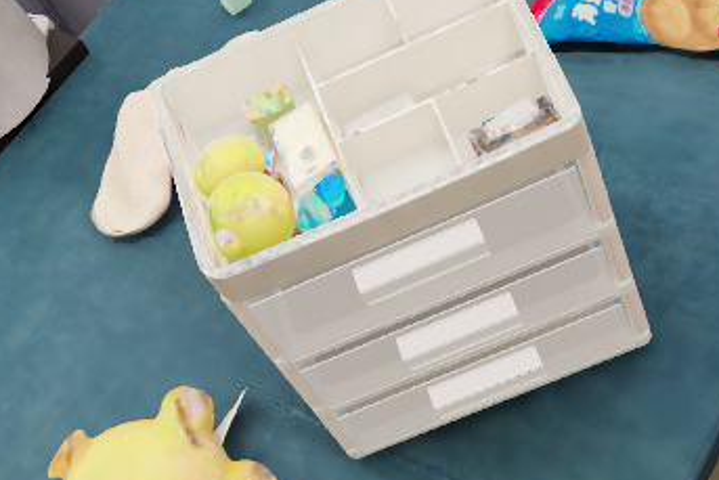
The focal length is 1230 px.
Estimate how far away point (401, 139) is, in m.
0.647
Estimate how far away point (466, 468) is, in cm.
76.3
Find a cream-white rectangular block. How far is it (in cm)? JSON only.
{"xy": [302, 154], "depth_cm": 66.1}
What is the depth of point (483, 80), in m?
0.630
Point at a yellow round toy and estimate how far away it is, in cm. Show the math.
Location: (250, 193)
Edge pixels: (224, 136), (262, 251)
Size in pixels = √((262 - 224)² + (251 - 136)²) = 121 px
Actual size ≈ 6.5 cm
Distance from the camera = focal length × actual size / size in pixels = 1230 × 6.5 / 121 = 66.1 cm
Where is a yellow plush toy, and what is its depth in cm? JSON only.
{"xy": [177, 472], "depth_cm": 74.2}
